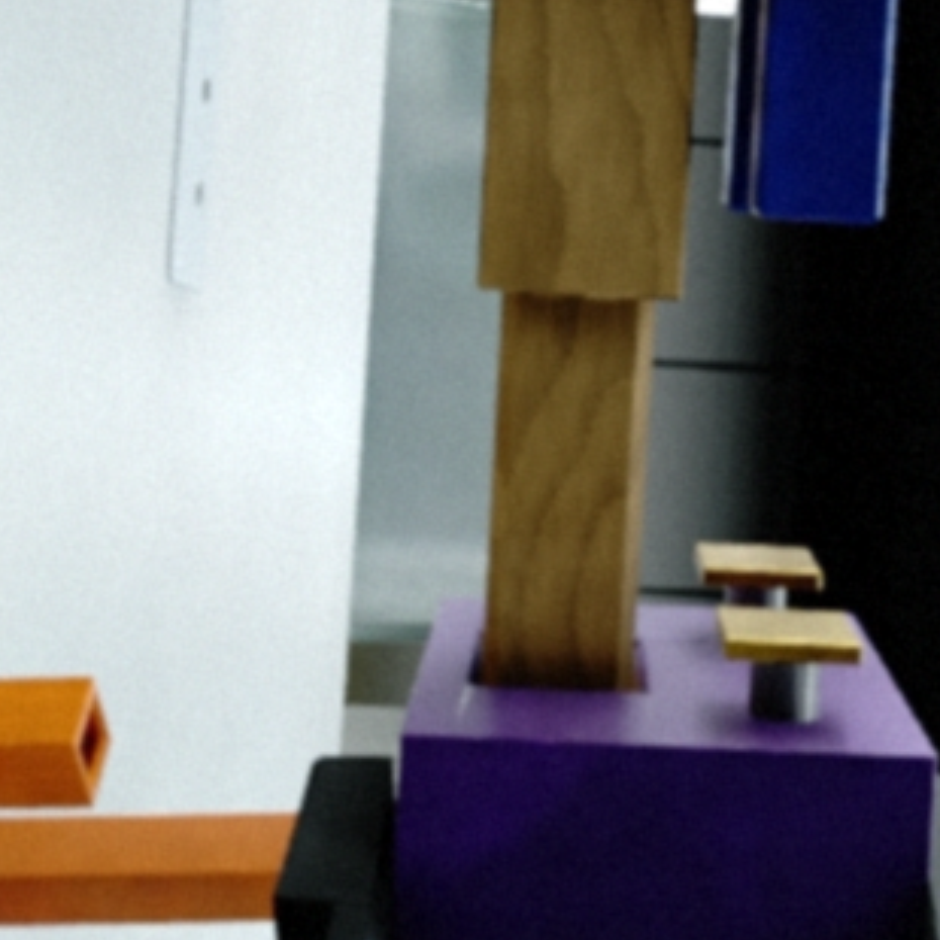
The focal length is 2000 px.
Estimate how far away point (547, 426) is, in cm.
18.1
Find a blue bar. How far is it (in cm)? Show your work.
Position in the image: (817, 125)
Edges: (755, 66), (891, 74)
Apparent size = sqrt((891 - 755)**2 + (74 - 66)**2) = 136 px
Real size ~ 1.2 cm
Distance from the camera = focal length * real size / apparent size = 2000 * 1.2 / 136 = 17.6 cm
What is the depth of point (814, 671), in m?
0.18
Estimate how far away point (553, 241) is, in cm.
17.5
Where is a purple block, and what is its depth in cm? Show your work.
Position in the image: (571, 811)
Edges: (397, 774), (936, 792)
Apparent size = sqrt((936 - 397)**2 + (792 - 774)**2) = 539 px
Real size ~ 4.5 cm
Distance from the camera = focal length * real size / apparent size = 2000 * 4.5 / 539 = 16.7 cm
